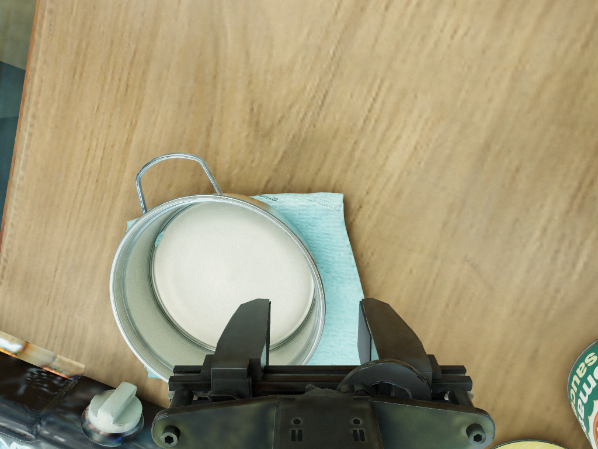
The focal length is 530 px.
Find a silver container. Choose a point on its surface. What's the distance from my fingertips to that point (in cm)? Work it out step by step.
Where the fingertips would meet: pixel (314, 322), depth: about 21.8 cm
Silver container: pixel (223, 237), depth: about 25.9 cm
Forward = object depth - fingertip depth = 25.9 - 21.8 = 4.1 cm
Right of the fingertips: about -4.4 cm
Down from the fingertips: about -3.4 cm
Distance = sqrt(forward^2 + right^2 + down^2) = sqrt(4.1^2 + (-4.4)^2 + (-3.4)^2) = 6.9 cm
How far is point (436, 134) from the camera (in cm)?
23.7
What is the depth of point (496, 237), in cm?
24.5
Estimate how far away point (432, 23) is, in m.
0.224
